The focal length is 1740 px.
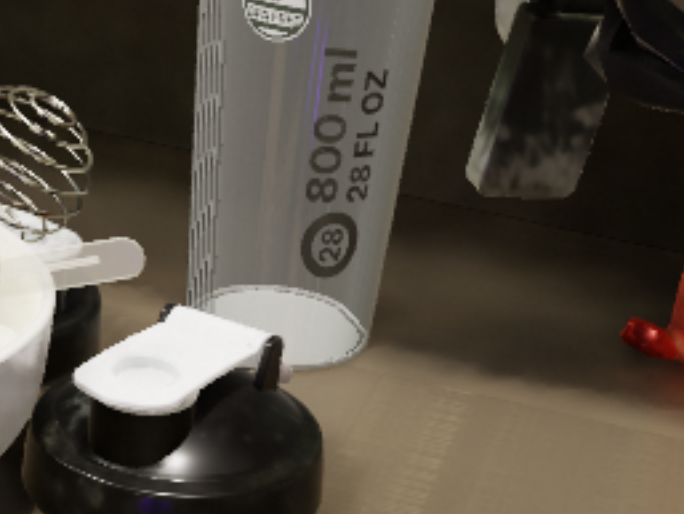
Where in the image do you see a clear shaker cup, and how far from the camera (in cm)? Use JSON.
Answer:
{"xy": [336, 102], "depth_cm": 60.5}

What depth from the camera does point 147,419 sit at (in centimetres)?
51.6

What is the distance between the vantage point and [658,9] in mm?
194

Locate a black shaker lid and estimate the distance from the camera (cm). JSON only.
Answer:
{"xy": [107, 451], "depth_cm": 52.2}

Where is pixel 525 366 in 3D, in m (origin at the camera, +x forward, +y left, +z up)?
(0.679, -0.072, -0.043)

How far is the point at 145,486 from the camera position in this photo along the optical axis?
0.52 m

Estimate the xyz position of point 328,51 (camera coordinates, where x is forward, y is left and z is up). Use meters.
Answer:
(0.595, 0.004, 0.069)

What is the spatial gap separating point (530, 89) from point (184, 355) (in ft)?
0.79

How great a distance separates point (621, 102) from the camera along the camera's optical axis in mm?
796

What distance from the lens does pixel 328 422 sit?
61.6 centimetres

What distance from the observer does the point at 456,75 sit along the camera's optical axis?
2.663ft

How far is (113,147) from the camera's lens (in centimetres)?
84.9

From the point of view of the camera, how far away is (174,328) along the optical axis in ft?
1.84

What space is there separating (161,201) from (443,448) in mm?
237
